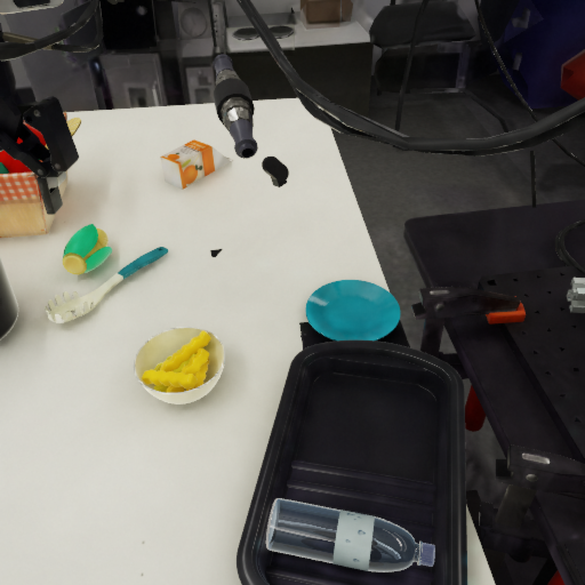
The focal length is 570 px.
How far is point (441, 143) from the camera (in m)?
0.257
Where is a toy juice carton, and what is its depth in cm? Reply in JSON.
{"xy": [195, 153], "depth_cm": 81.4}
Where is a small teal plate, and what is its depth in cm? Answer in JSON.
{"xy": [335, 319], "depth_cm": 60.5}
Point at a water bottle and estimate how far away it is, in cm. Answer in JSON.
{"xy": [346, 546], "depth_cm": 38.9}
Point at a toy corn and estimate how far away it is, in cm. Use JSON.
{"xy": [87, 238], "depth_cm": 65.9}
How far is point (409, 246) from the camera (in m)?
0.695
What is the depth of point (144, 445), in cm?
49.4
